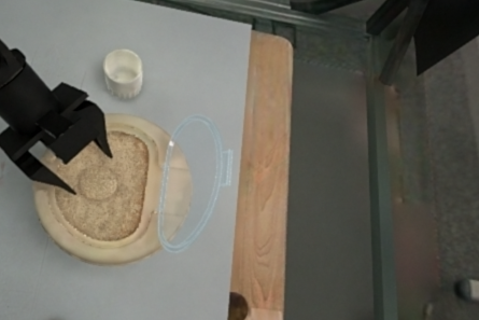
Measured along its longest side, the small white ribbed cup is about 0.09 m.
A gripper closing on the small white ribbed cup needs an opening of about 0.06 m.
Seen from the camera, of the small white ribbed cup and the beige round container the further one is the small white ribbed cup.
